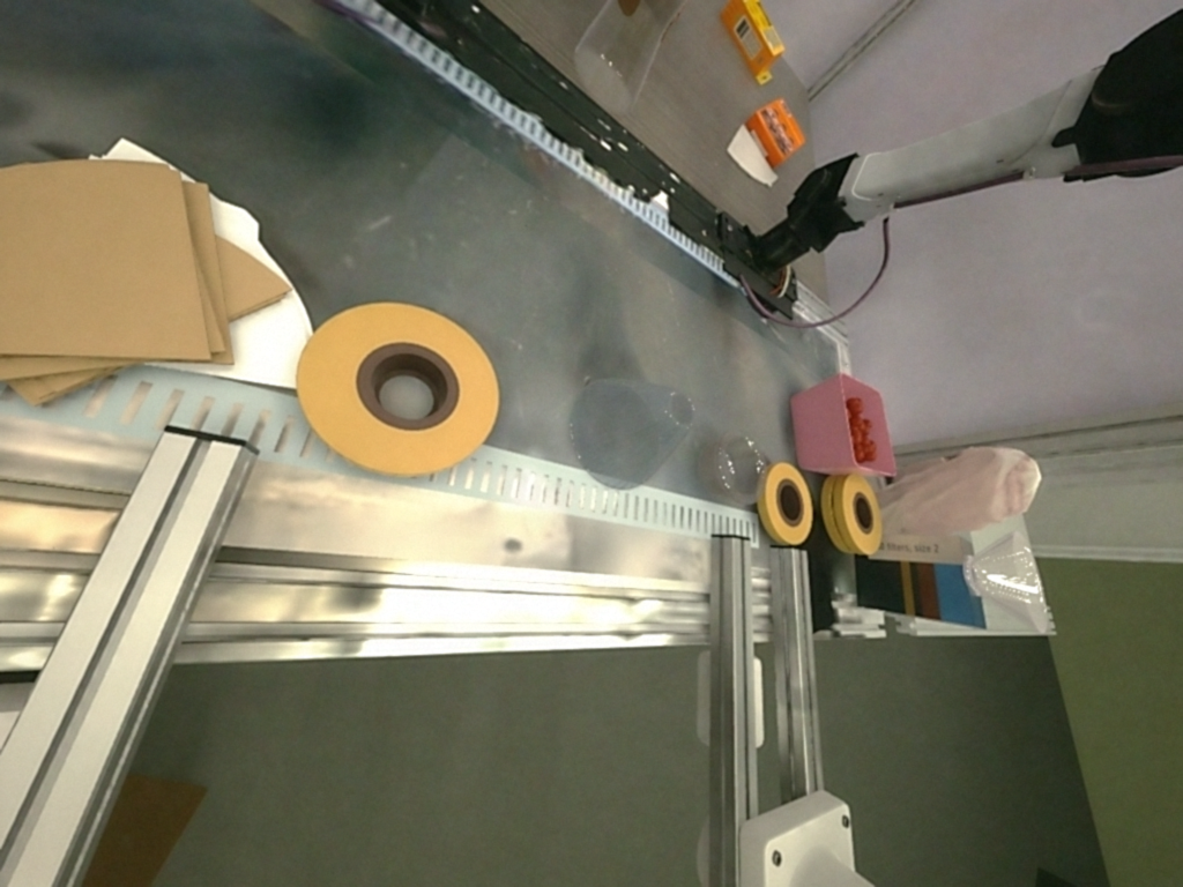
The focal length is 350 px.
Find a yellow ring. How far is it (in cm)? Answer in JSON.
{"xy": [339, 378], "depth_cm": 21.1}
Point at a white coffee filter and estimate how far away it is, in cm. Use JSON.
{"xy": [750, 159], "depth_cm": 65.3}
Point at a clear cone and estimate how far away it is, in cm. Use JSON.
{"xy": [602, 438], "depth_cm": 30.3}
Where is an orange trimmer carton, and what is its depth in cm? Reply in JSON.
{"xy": [771, 139], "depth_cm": 67.5}
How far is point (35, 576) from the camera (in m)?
0.160
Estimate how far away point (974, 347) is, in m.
0.569
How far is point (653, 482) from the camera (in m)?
0.365
